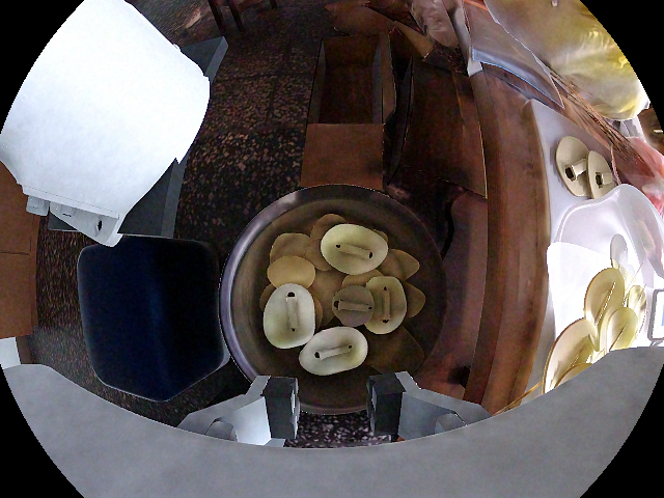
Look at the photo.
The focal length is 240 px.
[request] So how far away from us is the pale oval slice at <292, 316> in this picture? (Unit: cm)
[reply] 28.6 cm or so.
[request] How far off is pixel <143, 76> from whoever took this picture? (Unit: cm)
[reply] Depth: 7.6 cm.
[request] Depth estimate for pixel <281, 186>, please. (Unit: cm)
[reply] 57.9 cm.
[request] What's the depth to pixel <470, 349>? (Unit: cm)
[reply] 52.4 cm or so.
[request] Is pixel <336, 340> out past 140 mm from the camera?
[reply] Yes.
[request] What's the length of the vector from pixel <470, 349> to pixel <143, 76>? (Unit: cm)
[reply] roughly 73.3 cm
